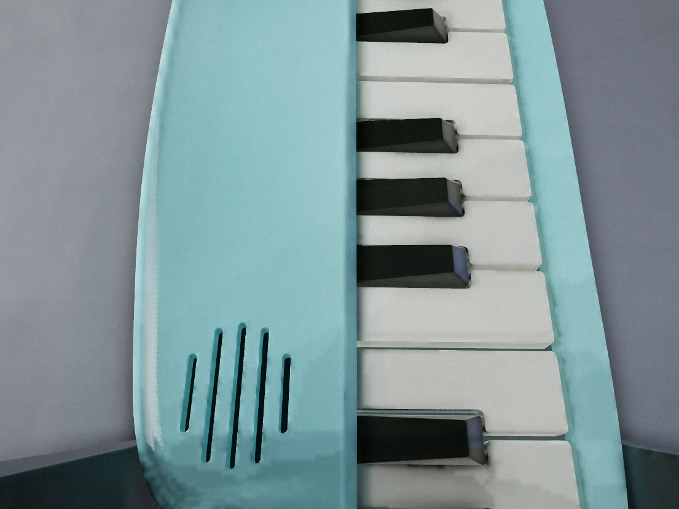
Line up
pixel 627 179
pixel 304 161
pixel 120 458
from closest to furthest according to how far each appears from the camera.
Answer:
pixel 120 458, pixel 304 161, pixel 627 179

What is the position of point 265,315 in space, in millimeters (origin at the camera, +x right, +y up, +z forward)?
(-13, -11, 94)

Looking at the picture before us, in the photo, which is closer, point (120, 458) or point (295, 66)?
point (120, 458)

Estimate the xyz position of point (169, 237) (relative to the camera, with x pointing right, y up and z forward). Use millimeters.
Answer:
(-31, 3, 101)

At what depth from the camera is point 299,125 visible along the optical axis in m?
0.110

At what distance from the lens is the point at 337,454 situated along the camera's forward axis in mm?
86

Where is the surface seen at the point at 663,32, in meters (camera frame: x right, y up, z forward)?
(0.095, 0.065, 0.157)

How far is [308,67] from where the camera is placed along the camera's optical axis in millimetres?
116

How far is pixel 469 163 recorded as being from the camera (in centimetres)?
11.0

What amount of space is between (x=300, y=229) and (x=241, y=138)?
24 mm

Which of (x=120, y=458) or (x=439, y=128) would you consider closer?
(x=120, y=458)

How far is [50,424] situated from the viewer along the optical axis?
113mm

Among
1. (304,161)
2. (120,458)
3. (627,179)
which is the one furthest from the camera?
(627,179)

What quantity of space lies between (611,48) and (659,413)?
0.102 metres

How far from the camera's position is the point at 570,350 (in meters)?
0.098

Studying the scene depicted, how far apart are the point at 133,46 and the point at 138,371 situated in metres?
0.102

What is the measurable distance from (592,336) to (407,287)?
0.035 metres

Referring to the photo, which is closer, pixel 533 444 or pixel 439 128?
pixel 533 444

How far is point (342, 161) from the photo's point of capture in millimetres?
107

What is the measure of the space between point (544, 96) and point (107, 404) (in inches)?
4.55

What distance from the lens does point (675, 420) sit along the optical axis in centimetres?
11.4

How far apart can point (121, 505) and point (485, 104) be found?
0.101 m

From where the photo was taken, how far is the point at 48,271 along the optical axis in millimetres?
126
